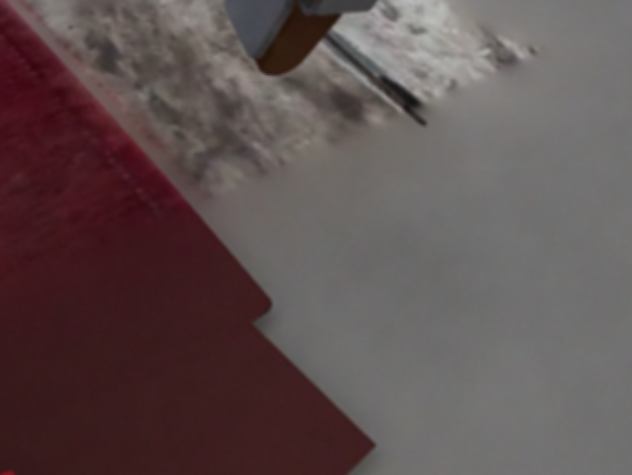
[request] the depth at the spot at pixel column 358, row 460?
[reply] 263mm.
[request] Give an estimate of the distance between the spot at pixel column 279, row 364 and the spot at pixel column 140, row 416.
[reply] 44mm.
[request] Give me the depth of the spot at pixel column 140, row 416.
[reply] 258mm.
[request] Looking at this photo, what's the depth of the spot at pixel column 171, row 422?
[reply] 259mm.
